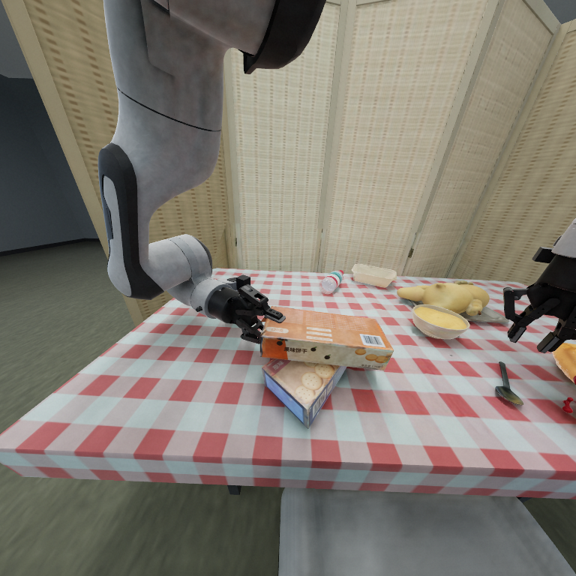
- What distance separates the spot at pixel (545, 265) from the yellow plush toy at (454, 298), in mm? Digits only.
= 910
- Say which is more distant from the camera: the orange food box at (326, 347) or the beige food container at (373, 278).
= beige food container
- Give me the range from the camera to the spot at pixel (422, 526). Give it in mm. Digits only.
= 400
